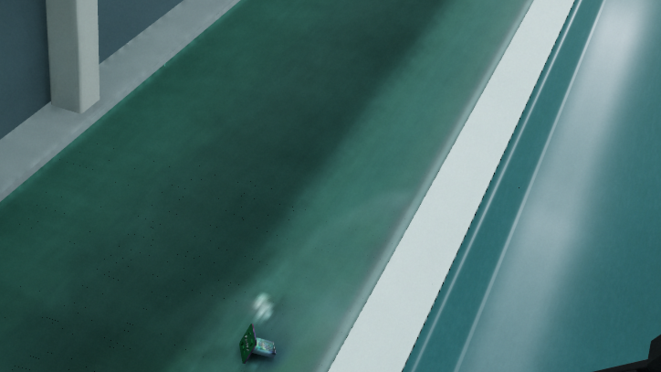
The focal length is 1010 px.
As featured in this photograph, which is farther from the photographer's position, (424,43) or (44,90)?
(424,43)

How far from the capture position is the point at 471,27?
1.258 m

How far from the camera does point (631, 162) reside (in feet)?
3.365

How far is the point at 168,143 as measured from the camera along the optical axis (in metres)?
0.971

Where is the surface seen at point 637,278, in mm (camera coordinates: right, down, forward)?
(259, 78, 870)

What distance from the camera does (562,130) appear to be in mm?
1064

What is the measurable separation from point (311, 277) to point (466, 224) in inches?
6.20

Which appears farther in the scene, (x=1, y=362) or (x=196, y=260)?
(x=196, y=260)

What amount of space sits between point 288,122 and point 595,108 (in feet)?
1.120

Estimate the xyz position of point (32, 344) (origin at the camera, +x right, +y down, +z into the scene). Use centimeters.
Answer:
(-21.7, 11.5, 73.2)

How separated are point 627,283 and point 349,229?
0.780ft

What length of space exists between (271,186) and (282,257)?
0.336ft

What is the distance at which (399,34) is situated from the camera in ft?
4.009

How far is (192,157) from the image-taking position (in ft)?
3.133

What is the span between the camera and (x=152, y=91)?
41.27 inches

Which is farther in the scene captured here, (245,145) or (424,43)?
(424,43)

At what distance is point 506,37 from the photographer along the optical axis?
48.98 inches
